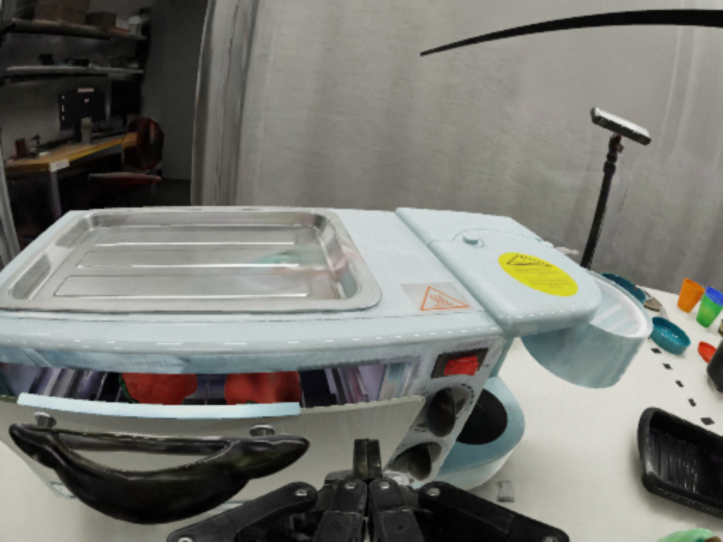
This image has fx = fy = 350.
Query: Now find how far the black rectangular tray at x=665, y=473 is from the green cup at x=715, y=309. (in centimetres)
Result: About 65.5 cm.
Query: In this image, which is closer: the orange cup at x=694, y=290 or the black rectangular tray at x=665, y=473?
Result: The black rectangular tray.
Query: The silver tray at x=324, y=256: more than 37 cm from the lens or not? (Y/N)
Result: N.
Query: Distance, the orange cup at x=694, y=290 to the silver tray at x=324, y=256? (in centimetres)
Result: About 101.9 cm.
